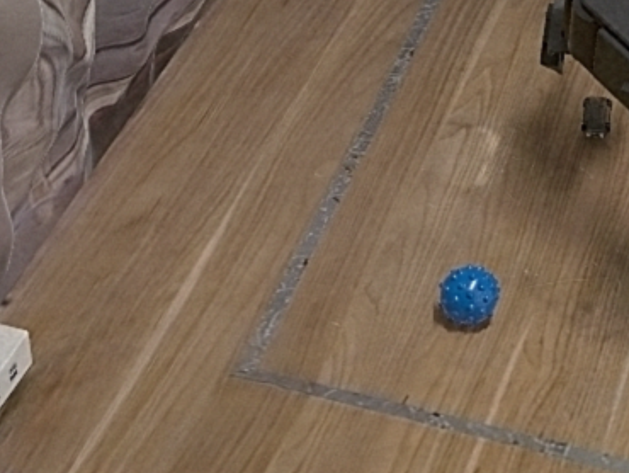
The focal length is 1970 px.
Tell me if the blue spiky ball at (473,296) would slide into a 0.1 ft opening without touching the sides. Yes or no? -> no
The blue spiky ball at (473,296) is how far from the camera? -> Roughly 6.4 ft from the viewpoint.
